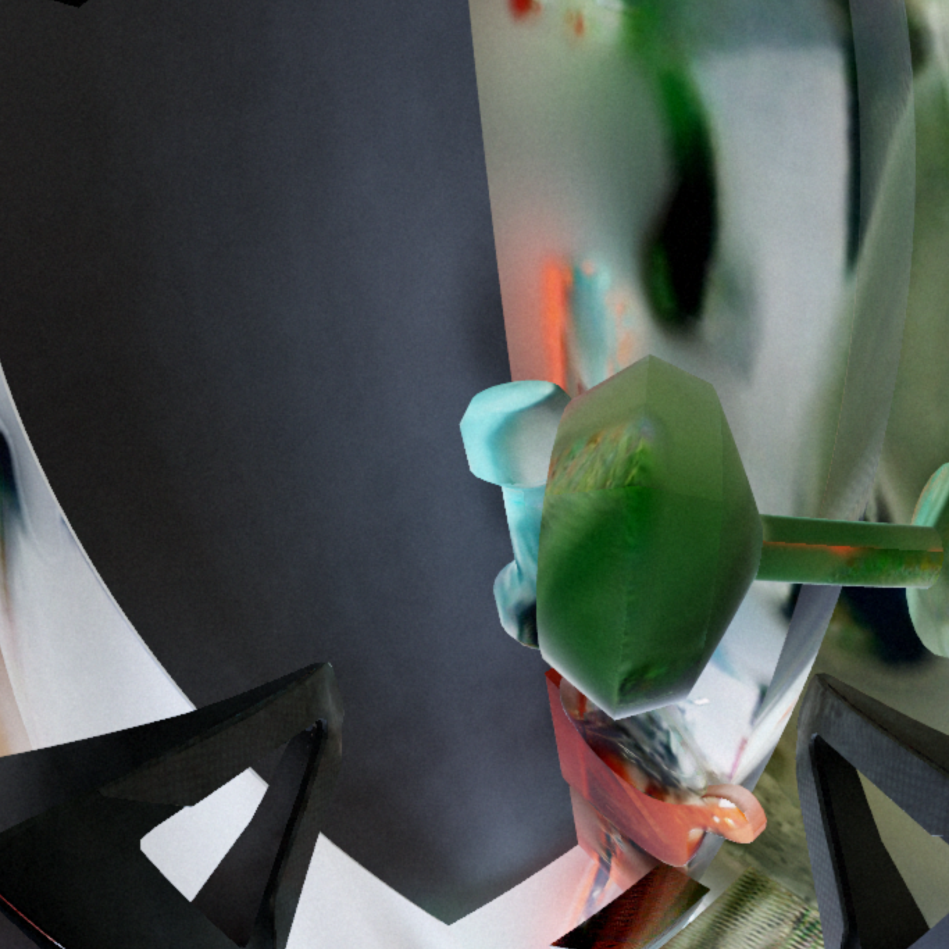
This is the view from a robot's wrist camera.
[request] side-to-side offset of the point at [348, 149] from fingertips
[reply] left: 134 mm
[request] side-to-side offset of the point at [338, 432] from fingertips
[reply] left: 153 mm
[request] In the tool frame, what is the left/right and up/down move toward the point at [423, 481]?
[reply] left: 111 mm; down: 51 mm
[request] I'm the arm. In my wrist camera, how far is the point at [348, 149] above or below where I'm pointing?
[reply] up: 173 mm
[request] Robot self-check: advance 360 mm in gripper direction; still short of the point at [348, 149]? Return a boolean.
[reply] false
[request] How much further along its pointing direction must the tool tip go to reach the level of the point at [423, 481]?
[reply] approx. 268 mm
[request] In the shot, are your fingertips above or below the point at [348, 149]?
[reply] below
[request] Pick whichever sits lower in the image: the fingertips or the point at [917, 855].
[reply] the point at [917, 855]
